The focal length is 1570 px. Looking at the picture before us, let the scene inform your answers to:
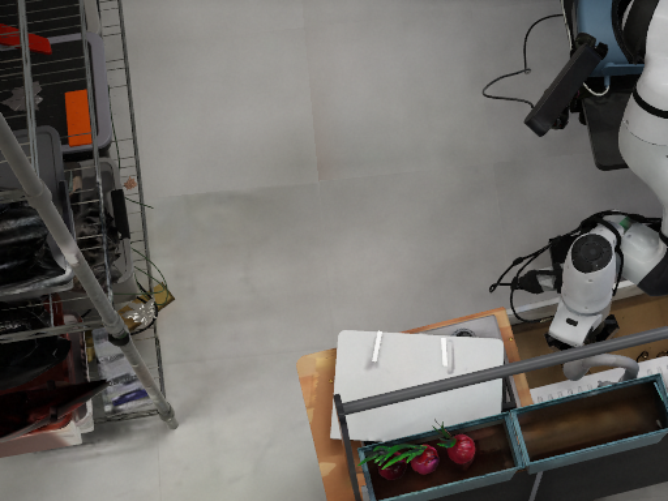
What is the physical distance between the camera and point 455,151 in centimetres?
360.0

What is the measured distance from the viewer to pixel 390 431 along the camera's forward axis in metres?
2.744

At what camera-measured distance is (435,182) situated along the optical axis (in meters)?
3.576

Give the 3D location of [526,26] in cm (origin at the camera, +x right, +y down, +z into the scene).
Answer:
(45.5, -52.9, 370.5)

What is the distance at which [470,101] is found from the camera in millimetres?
3644

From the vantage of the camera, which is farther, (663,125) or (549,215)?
(549,215)

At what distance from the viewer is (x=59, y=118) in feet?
10.853

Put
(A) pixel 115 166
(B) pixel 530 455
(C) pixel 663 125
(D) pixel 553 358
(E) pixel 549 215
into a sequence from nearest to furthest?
(D) pixel 553 358 → (C) pixel 663 125 → (B) pixel 530 455 → (A) pixel 115 166 → (E) pixel 549 215

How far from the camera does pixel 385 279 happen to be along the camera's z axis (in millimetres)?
3499

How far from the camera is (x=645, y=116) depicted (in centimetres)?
246.5

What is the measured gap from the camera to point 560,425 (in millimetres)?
2669

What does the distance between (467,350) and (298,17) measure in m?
1.251

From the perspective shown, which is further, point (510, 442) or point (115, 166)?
point (115, 166)

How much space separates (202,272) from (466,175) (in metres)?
0.638

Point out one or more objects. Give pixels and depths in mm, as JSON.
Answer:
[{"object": "red vegetable", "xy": [428, 463], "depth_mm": 2589}, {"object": "teal planter box", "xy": [599, 409], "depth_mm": 2677}]

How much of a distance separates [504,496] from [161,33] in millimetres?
1445

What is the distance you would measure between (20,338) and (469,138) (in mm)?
1283

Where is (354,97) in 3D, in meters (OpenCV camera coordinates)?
(0.047, -0.358, 3.663)
